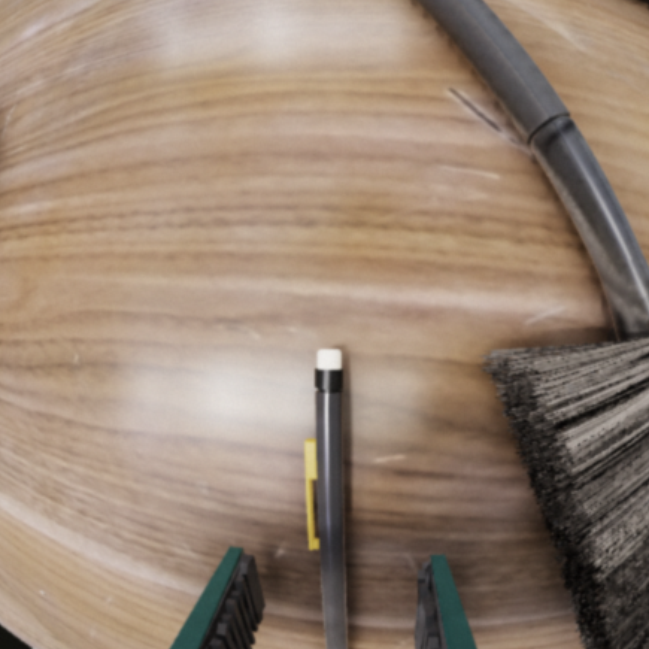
### Which is closer: pixel x=645, y=303, the pen located at x=334, y=597?
Pixel x=645, y=303

### Of pixel x=9, y=312 and pixel x=560, y=337, which one is farther from the camera?
Pixel x=9, y=312

### Compute the depth of pixel x=11, y=384 in camera coordinates. No need to be exact. Say it as you would aloud.
Twelve centimetres

### What distance separates pixel x=76, y=240 from the camera? No need to be exact. Say it as you would aloud.
Twelve centimetres

### Tell me the distance between the camera and pixel x=442, y=604. No need to be exact. Say it as you would aloud.
Seven centimetres

### how far pixel x=560, y=337 from the pen located at x=334, y=597
No need to be exact. Say it as you would aloud.
Ten centimetres

